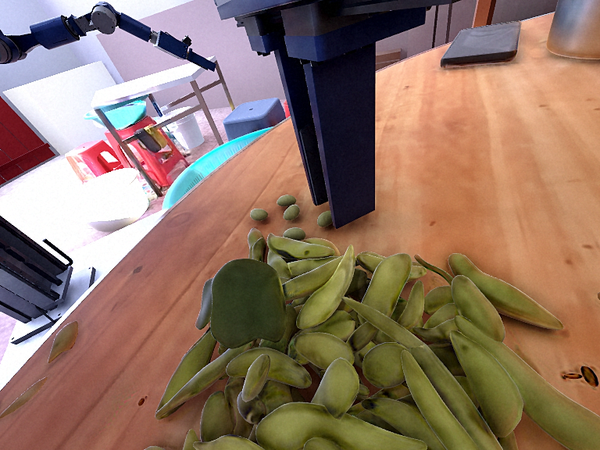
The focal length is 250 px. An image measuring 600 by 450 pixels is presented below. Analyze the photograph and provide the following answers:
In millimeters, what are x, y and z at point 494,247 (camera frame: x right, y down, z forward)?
(93, 11, 121)

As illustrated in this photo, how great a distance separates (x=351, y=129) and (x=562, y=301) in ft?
0.352

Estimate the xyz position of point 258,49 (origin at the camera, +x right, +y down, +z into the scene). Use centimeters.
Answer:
(-1.9, -8.1, 11.7)

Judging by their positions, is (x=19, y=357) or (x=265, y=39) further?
(x=19, y=357)

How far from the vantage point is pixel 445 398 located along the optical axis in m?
0.068

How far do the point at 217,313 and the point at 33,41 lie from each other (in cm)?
111.3

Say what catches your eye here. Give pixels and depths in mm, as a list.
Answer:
- small pod scrap [66, 335]: 138 mm
- black phone [474, 47]: 320 mm

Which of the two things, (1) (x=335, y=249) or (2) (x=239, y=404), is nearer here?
(2) (x=239, y=404)

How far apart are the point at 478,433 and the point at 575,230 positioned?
0.112 meters

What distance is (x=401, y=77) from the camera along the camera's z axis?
1.085 ft

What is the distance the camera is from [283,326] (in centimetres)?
8.3

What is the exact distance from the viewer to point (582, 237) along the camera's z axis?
4.53 inches

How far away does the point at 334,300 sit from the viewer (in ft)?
0.298

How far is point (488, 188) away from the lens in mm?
151

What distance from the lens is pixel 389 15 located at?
72 mm

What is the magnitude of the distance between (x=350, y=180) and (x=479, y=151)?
11.6 cm

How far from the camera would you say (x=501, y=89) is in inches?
9.53

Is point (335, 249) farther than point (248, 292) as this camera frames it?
Yes
